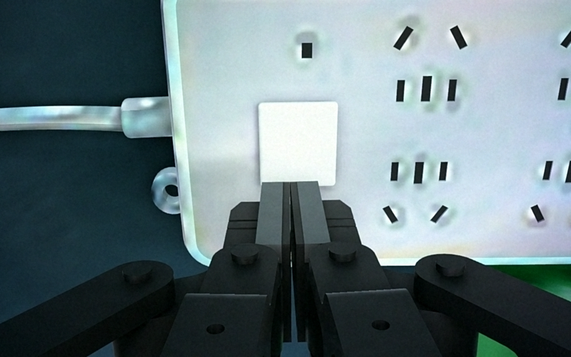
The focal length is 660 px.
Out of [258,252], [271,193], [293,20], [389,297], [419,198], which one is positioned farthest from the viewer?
[419,198]

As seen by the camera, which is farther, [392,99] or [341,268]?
[392,99]

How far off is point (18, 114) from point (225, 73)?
7.0 centimetres

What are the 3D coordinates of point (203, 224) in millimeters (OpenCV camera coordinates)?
(-25, 14, 201)

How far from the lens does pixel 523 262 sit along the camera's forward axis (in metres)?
0.208

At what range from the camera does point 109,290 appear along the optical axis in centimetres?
10.8

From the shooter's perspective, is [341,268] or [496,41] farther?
[496,41]

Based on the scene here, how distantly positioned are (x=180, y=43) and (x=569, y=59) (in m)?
0.104

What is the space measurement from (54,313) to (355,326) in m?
0.047

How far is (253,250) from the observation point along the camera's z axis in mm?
117

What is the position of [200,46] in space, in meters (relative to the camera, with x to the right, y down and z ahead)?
(-0.023, -0.035, 0.174)

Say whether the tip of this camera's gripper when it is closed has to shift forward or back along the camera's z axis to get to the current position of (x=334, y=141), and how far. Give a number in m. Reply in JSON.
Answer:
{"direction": "forward", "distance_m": 0.028}

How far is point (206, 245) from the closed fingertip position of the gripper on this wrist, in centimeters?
5.5

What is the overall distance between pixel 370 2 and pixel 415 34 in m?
0.015

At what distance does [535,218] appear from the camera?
200mm

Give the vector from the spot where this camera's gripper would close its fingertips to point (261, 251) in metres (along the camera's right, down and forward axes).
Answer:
(-0.006, 0.001, -0.037)

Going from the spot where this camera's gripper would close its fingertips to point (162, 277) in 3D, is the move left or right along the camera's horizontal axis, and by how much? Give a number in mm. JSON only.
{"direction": "left", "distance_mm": 22}

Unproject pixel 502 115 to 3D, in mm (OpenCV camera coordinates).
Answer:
(61, -18, 184)

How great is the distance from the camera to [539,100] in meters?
0.181

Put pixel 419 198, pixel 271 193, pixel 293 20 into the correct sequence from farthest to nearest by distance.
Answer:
pixel 419 198, pixel 293 20, pixel 271 193

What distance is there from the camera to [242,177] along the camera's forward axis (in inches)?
7.59

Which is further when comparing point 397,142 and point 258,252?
point 397,142

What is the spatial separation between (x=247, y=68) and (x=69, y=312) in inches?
3.67

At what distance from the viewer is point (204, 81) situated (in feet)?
0.586

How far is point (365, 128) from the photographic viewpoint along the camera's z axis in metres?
0.185

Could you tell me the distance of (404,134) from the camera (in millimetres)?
186
